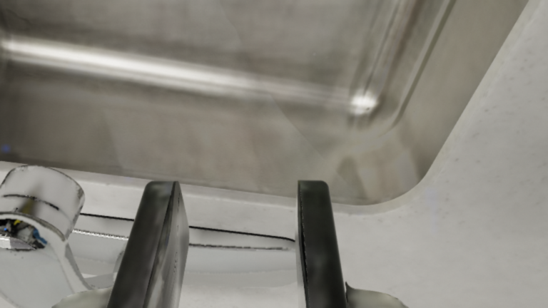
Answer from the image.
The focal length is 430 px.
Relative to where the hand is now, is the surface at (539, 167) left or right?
Right.

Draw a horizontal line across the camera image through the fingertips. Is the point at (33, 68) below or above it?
Above.

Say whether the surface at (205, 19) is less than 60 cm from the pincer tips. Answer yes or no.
Yes.

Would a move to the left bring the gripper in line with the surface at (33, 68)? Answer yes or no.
Yes.

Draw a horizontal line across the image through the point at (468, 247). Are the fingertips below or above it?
Above.

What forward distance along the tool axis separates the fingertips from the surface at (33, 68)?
Around 27.6 cm.

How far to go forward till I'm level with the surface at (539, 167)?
Around 14.2 cm.

